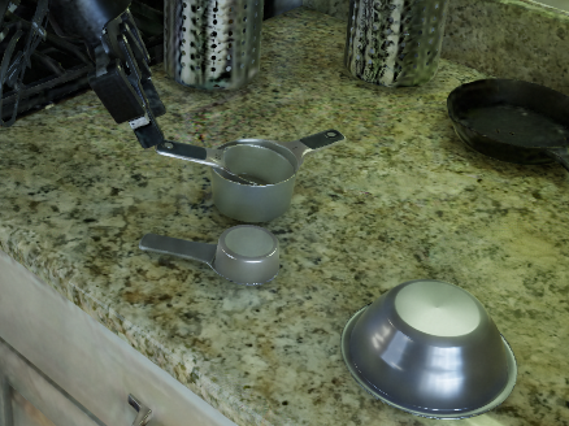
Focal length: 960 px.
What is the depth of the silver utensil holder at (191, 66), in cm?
112.3
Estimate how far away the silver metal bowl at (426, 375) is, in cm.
71.8
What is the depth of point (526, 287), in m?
0.853
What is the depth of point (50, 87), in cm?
109.5
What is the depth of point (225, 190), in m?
0.907
